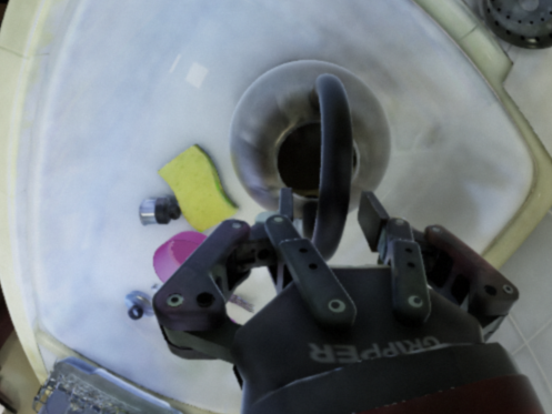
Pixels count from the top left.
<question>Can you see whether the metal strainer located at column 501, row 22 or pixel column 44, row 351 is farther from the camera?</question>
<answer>Pixel column 44, row 351.</answer>
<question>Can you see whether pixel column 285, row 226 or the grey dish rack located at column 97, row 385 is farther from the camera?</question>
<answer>The grey dish rack located at column 97, row 385.</answer>
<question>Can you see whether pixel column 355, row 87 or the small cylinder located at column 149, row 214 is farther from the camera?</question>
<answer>The small cylinder located at column 149, row 214.</answer>
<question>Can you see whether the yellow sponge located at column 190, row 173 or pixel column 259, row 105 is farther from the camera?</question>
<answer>The yellow sponge located at column 190, row 173.</answer>
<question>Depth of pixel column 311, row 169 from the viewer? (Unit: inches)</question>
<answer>14.8 in.</answer>
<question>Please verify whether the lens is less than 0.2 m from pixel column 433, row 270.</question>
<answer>Yes.</answer>
